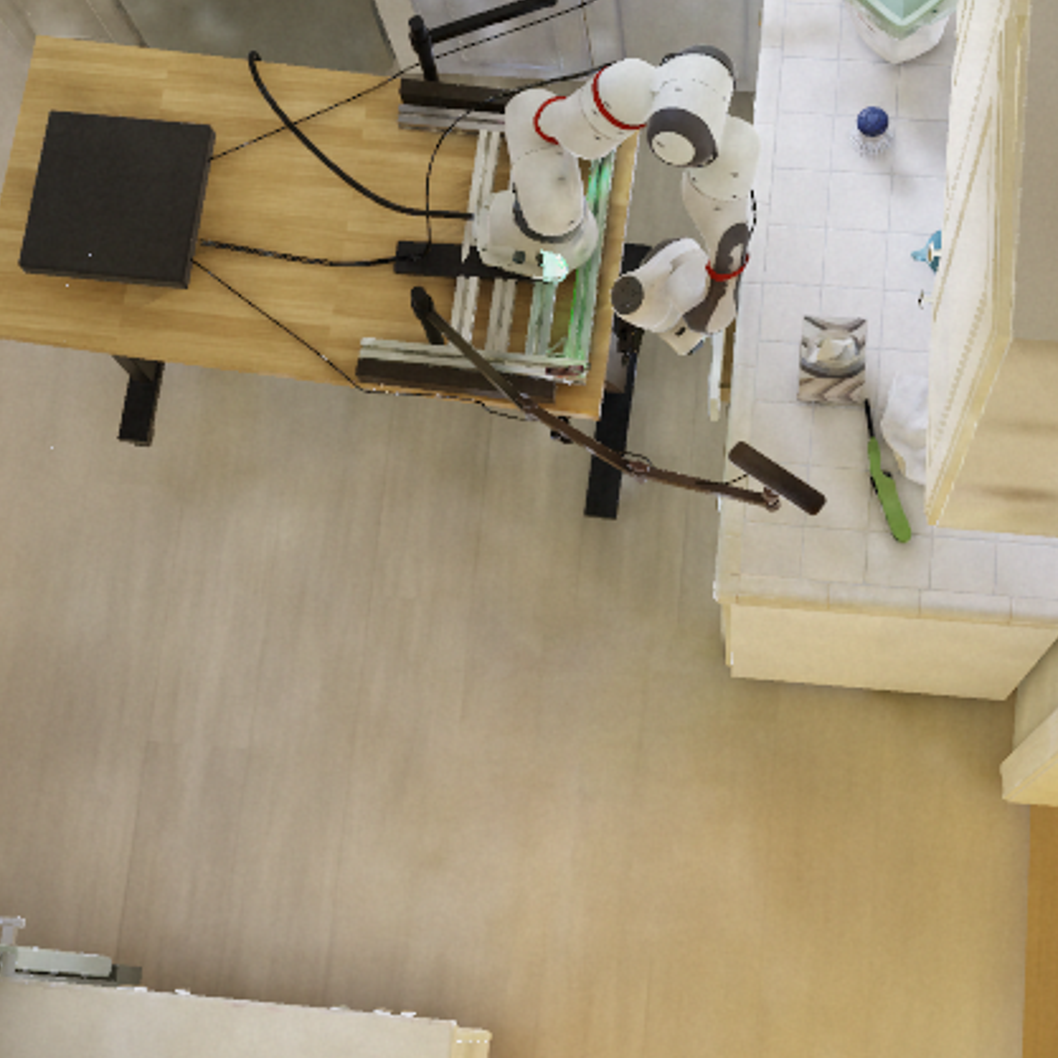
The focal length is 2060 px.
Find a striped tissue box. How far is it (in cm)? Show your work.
Pixel: (833, 369)
Opposite edges: (829, 400), (834, 317)
Span in the image = √((834 - 829)² + (400 - 317)²) = 83 px
Real span ≈ 15.2 cm
Distance from the camera = focal length × real span / span in the image = 2060 × 15.2 / 83 = 377.3 cm
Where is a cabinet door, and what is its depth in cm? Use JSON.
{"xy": [988, 232], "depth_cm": 234.7}
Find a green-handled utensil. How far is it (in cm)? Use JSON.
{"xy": [899, 529], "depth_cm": 355.6}
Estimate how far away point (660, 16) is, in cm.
438.9
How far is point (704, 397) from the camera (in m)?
4.639
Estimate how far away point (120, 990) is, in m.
3.484
